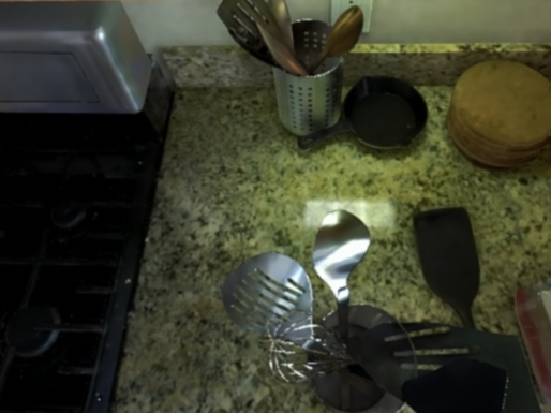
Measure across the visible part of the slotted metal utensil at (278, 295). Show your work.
Real span: about 10.1 cm
Endpoints: (222, 295), (311, 295)
Span in the image = 311 - 222 = 89 px
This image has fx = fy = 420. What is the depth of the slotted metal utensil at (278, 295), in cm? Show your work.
Distance from the camera = focal length * real span / span in the image = 420 * 10.1 / 89 = 47.7 cm
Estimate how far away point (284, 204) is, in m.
0.75
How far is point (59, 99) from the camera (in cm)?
68.0
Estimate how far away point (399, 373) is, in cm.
46.6
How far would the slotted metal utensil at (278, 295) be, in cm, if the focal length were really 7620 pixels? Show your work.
Distance from the camera = focal length * real span / span in the image = 7620 * 10.1 / 89 = 864.7 cm
